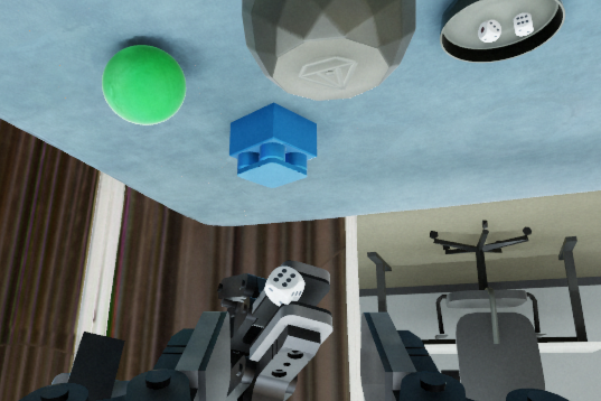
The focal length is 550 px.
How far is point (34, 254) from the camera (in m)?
0.934
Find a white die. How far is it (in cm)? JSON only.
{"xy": [279, 286], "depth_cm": 20.9}
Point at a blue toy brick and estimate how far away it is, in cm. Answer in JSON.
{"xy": [280, 140], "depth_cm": 51.7}
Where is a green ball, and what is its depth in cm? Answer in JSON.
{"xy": [129, 85], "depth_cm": 40.8}
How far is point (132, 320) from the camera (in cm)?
97.5
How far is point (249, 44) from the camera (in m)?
0.228
